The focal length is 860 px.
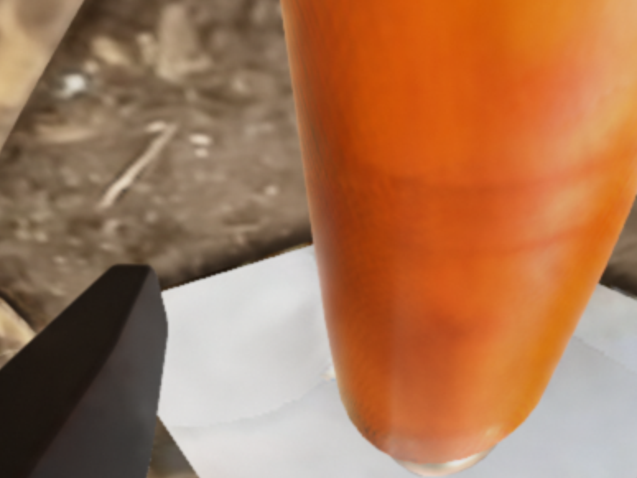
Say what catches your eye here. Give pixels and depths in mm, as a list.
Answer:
- short wood offcut (10, 25): 126 mm

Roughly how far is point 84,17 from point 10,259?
5.7 cm

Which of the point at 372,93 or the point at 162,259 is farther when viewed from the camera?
the point at 162,259

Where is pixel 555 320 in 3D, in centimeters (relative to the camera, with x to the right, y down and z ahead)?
(2.1, 0.7, 7.4)

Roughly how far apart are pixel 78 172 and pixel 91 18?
0.102 feet

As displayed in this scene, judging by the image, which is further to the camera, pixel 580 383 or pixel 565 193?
pixel 580 383

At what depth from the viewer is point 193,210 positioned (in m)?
0.160

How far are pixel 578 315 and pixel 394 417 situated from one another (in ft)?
0.068

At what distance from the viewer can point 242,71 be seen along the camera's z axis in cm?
13.8

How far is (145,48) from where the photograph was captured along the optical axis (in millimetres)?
137

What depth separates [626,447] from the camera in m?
0.181

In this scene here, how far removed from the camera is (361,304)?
7.3 cm

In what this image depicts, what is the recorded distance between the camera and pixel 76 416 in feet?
0.238

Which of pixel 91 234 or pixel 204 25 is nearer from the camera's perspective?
pixel 204 25

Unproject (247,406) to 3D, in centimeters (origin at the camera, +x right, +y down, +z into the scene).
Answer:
(-1.5, 3.6, 18.7)

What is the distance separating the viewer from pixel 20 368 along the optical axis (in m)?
0.076

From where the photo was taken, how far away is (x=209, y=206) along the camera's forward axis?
0.522 feet
